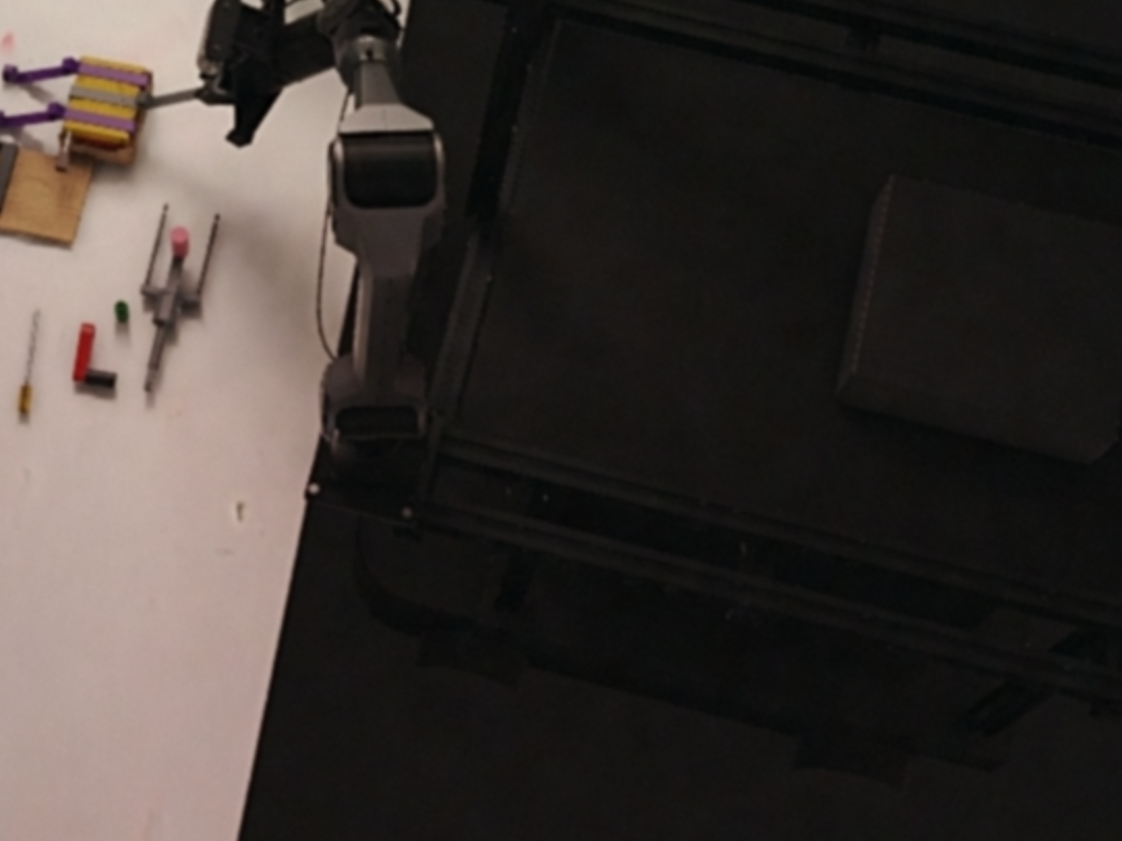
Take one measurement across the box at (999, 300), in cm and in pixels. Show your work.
Real size ≈ 24.0 cm
Edges: (967, 434), (1022, 205)
Apparent size = √((1022 - 967)² + (434 - 205)²) = 236 px
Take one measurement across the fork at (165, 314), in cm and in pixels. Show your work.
Real size ≈ 16.7 cm
Edges: (150, 391), (184, 228)
Apparent size = √((184 - 150)² + (391 - 228)²) = 167 px
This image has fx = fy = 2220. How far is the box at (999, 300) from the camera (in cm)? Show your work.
Depth = focal length × real size / apparent size = 2220 × 24.0 / 236 = 225.8 cm
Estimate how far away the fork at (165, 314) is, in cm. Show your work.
Depth = focal length × real size / apparent size = 2220 × 16.7 / 167 = 222.0 cm
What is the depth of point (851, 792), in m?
2.79
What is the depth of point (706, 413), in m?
2.24
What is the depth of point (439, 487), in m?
2.77
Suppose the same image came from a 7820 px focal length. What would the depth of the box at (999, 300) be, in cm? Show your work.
Depth = focal length × real size / apparent size = 7820 × 24.0 / 236 = 795.3 cm
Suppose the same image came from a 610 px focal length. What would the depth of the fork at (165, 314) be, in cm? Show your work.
Depth = focal length × real size / apparent size = 610 × 16.7 / 167 = 61.0 cm
